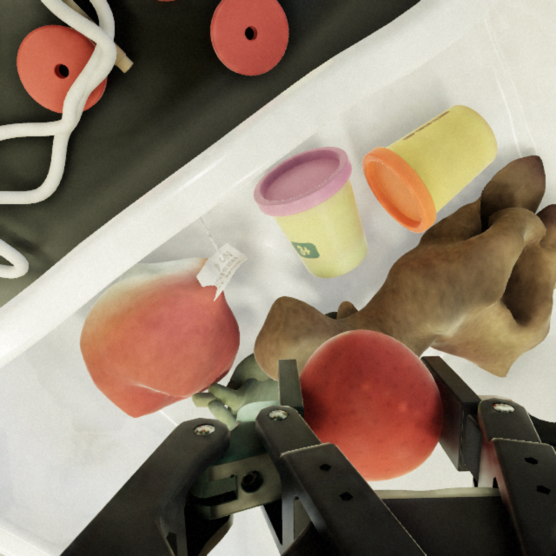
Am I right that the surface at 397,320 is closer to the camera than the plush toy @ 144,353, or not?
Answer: no
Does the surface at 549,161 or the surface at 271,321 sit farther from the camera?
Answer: the surface at 549,161
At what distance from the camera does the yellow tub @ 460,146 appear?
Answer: 0.233 m
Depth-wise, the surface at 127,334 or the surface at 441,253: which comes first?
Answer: the surface at 127,334
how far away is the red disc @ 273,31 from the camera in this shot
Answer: 0.222 m
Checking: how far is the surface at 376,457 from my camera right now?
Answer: 0.132 m
